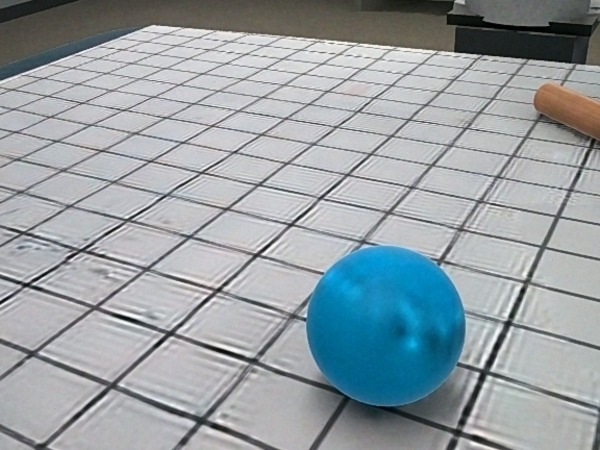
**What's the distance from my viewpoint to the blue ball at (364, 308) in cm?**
about 24.8 cm

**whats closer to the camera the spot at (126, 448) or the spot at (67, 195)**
the spot at (126, 448)

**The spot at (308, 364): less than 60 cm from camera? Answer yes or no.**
yes

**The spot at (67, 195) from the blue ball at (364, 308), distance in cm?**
about 28.4 cm

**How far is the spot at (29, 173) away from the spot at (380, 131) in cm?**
about 26.3 cm

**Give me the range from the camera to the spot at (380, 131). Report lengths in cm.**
about 53.8 cm

